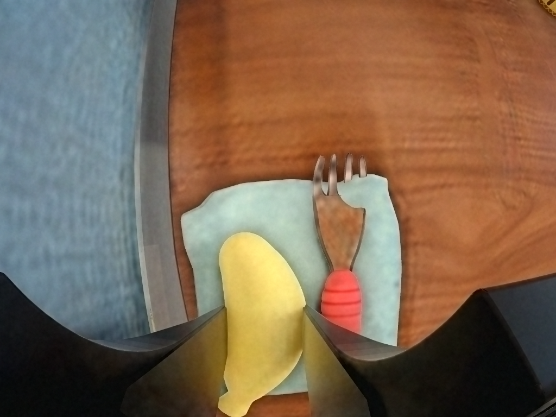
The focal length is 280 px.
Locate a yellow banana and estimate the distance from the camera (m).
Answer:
[263, 355], 0.106 m

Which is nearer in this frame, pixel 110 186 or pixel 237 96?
pixel 110 186

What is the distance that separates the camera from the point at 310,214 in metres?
0.129

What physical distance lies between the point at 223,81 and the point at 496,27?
20.4 centimetres

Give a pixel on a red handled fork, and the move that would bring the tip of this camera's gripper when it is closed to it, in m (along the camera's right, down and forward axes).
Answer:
(338, 291), offset (0.033, -0.011, -0.006)

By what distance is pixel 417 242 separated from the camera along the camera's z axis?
0.137 metres

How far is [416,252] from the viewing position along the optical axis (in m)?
0.137

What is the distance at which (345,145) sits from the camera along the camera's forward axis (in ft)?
0.456

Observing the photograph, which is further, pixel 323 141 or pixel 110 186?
pixel 323 141

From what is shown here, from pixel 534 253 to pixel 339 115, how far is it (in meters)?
0.161

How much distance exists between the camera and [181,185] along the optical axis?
0.143 metres

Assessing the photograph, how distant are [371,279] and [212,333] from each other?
0.078 m

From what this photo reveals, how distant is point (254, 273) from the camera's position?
109 mm

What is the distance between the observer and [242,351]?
107mm

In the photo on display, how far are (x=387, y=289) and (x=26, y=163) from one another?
15.5 cm

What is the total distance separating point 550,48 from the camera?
0.429 feet

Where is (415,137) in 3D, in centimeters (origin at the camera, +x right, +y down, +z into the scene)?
(7.5, -3.8, 13.7)

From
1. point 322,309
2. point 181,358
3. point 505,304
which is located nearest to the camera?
point 505,304

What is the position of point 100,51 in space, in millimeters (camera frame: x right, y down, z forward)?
(-83, -73, 99)
